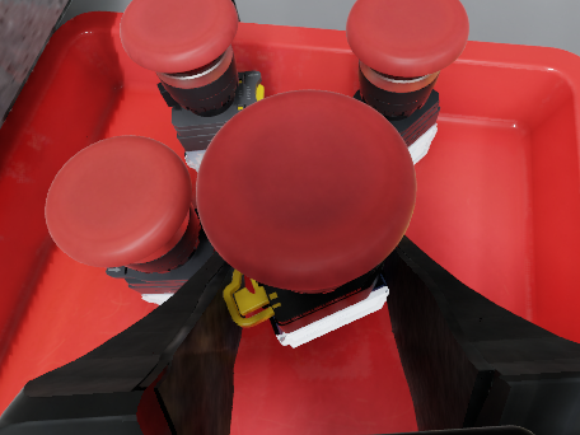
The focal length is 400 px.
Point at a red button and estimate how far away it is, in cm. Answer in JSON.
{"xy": [326, 216], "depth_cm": 6.0}
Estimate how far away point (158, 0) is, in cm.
12.4
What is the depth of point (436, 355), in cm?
7.7
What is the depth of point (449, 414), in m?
0.069
